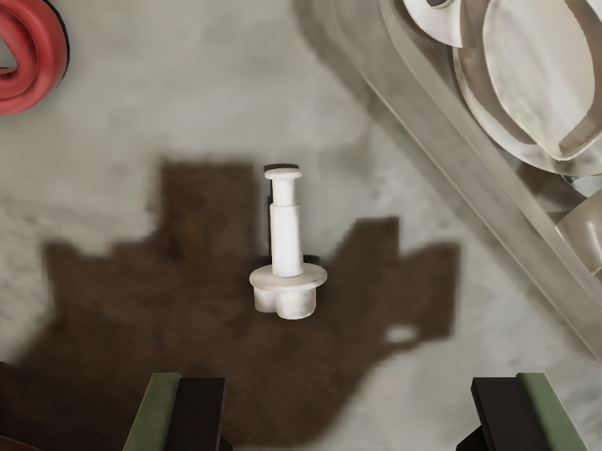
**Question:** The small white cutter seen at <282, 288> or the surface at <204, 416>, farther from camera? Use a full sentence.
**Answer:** In this photo, of the small white cutter seen at <282, 288> and the surface at <204, 416>, the more distant one is the small white cutter seen at <282, 288>.

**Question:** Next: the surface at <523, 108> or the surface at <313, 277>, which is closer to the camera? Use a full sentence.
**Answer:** In the comparison between the surface at <523, 108> and the surface at <313, 277>, the closer to the camera is the surface at <523, 108>.

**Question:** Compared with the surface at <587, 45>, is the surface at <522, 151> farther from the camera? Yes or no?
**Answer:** Yes.

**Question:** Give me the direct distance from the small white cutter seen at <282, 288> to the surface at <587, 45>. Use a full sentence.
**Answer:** distance from the small white cutter seen at <282, 288> to the surface at <587, 45> is roughly 9.0 centimetres

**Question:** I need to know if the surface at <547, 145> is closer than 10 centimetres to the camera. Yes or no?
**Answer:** No.

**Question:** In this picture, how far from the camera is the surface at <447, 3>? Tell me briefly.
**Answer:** The scene depth at the surface at <447, 3> is 14.0 centimetres.

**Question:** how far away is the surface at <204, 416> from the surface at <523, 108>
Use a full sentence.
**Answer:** The surface at <204, 416> lies at a distance from the surface at <523, 108> of about 9.8 centimetres.

